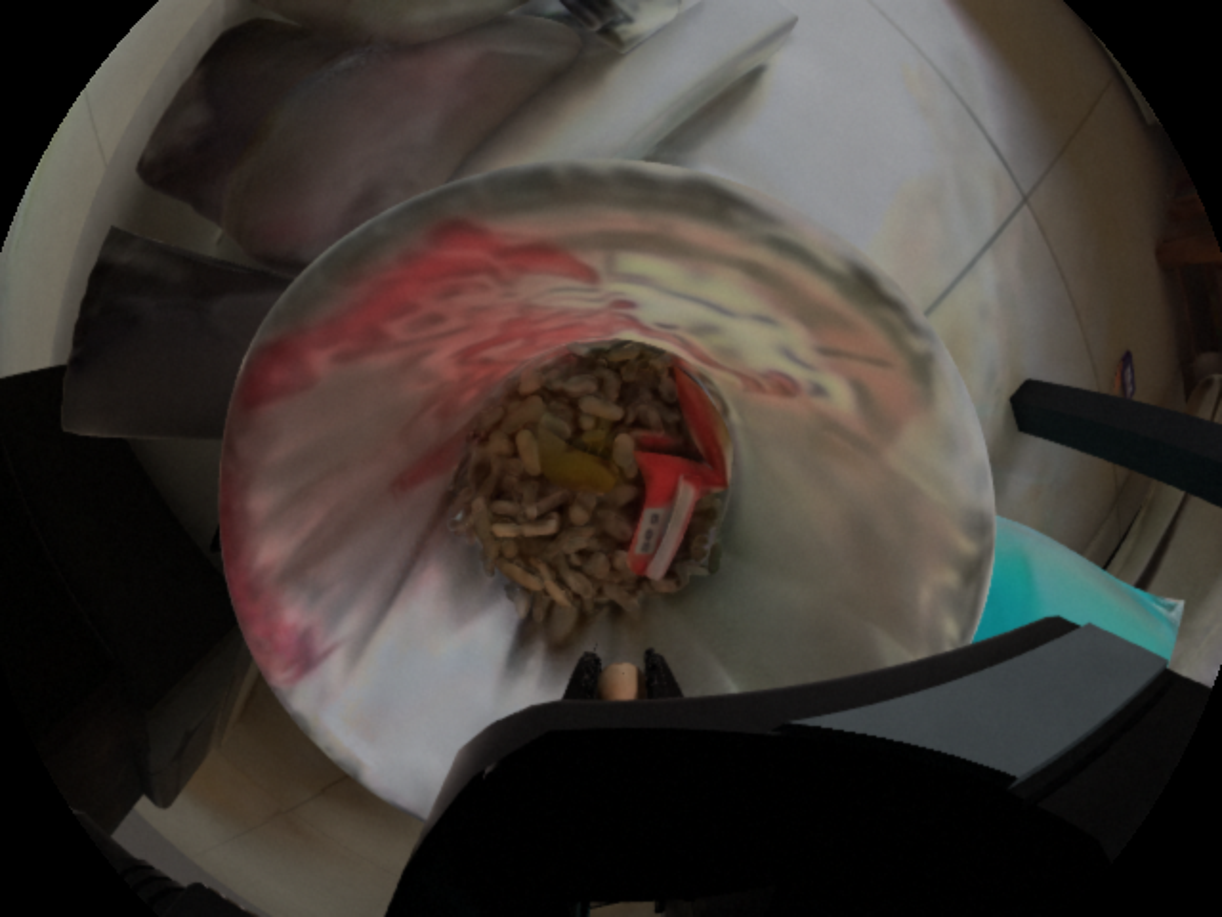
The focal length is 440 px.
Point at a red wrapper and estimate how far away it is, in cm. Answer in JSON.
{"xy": [688, 476], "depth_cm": 24.8}
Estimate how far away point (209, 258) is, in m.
0.133
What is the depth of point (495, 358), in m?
0.205
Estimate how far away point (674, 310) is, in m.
0.161
